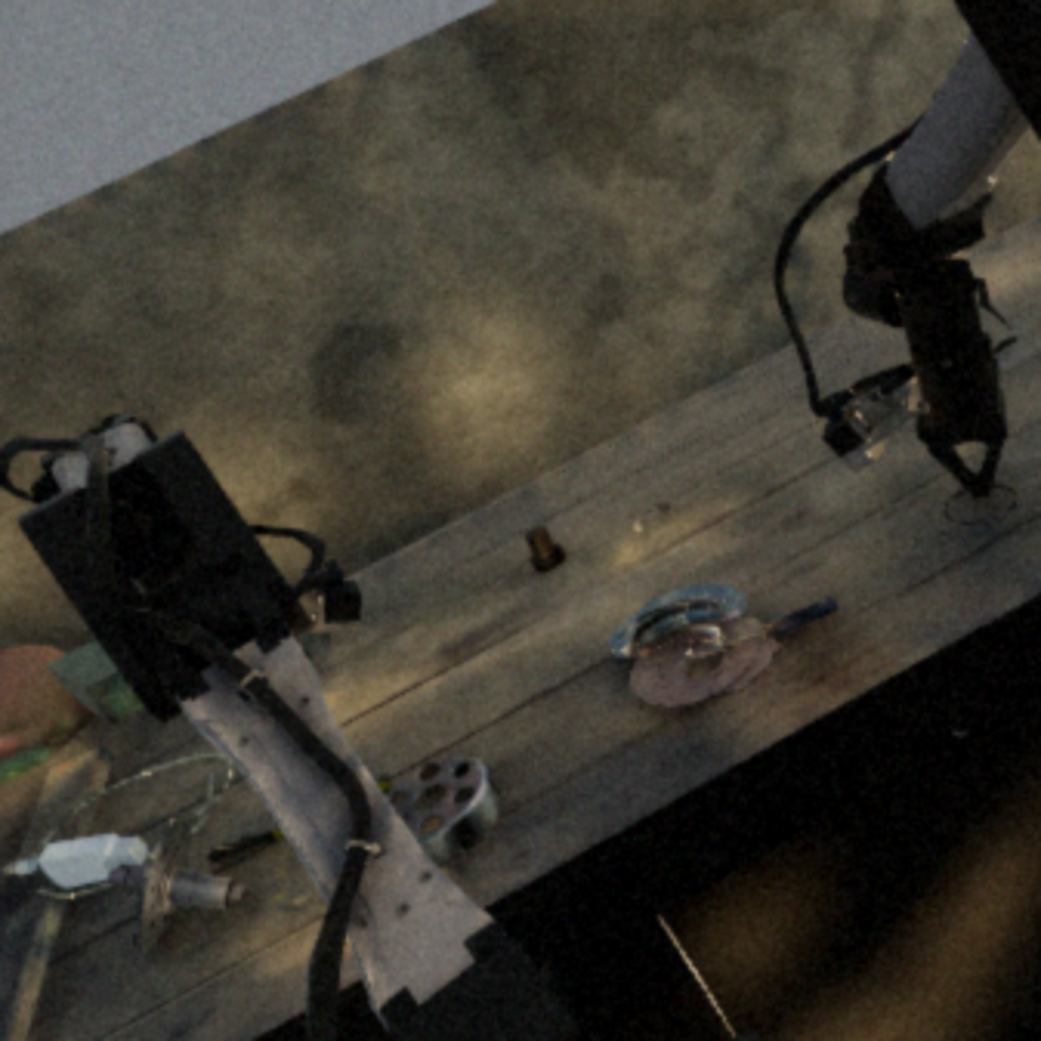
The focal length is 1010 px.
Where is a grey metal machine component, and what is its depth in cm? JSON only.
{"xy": [162, 885], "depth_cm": 79.4}
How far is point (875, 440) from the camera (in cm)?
85.8
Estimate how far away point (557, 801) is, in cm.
77.6
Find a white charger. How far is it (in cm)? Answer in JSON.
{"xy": [106, 857], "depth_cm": 88.0}
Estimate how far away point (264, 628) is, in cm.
50.4
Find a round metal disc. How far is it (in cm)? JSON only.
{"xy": [477, 813], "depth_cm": 76.5}
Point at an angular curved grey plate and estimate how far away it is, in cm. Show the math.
Pixel: (702, 597)
Edge pixels: (608, 642), (740, 592)
Span in pixels = √((740 − 608)² + (642 − 592)²) = 141 px
Actual span ≈ 12.2 cm
Depth = focal length × actual span ÷ span in pixels = 1010 × 12.2 ÷ 141 = 87.4 cm
